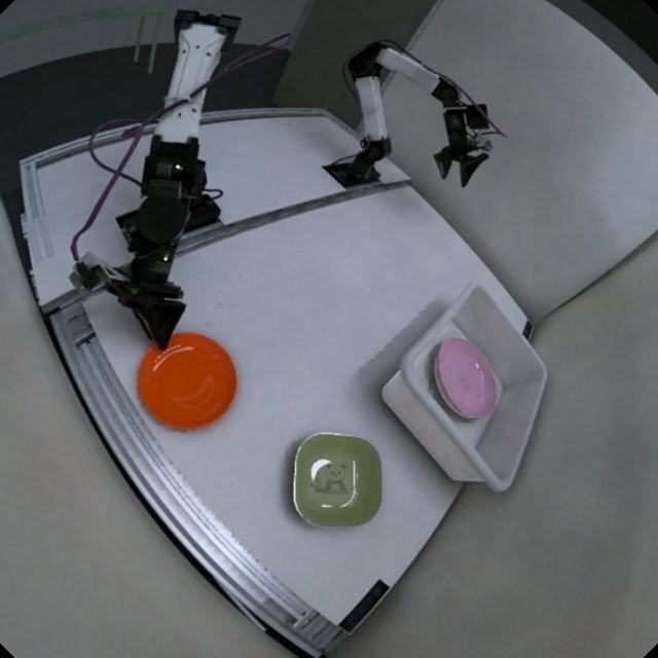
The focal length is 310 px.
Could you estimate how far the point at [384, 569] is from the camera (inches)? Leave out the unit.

16.2

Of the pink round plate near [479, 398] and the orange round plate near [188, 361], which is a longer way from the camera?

pink round plate

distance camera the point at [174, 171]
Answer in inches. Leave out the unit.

13.2

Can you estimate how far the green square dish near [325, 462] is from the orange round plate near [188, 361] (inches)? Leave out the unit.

10.5

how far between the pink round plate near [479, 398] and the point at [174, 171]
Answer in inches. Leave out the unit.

29.2

